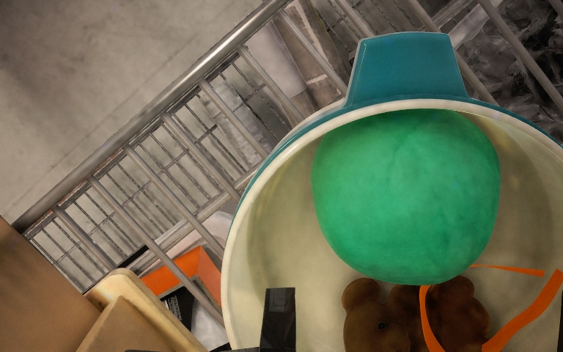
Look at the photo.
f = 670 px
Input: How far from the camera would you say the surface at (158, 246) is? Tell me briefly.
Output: 27.5 cm or so.
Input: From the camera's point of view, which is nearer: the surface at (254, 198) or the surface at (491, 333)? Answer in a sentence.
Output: I'd say the surface at (254, 198).
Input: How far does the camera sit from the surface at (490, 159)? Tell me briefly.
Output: 21.1 cm, roughly.
